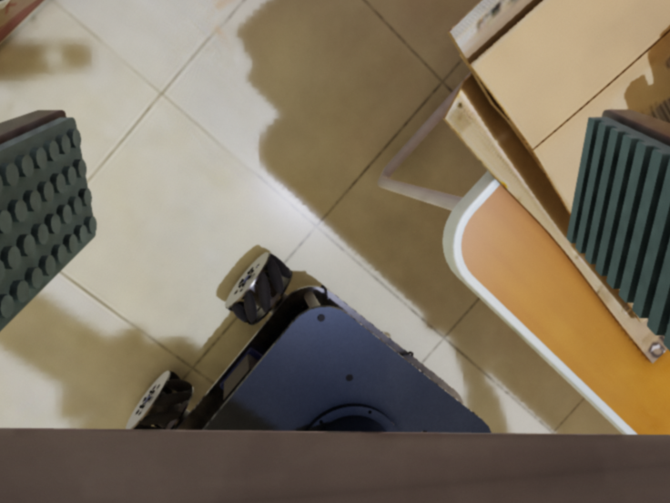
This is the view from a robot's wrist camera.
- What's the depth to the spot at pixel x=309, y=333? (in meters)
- approx. 0.975 meters
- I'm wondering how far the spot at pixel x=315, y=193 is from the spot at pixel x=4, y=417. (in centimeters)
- approx. 79.1 centimeters
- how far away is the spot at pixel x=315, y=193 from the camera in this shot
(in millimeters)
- approx. 1199 millimeters
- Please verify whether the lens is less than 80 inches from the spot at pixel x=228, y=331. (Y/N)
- Y
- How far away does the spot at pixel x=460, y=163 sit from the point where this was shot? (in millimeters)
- approx. 1248 millimeters
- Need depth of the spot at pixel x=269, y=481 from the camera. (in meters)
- approx. 0.023 meters
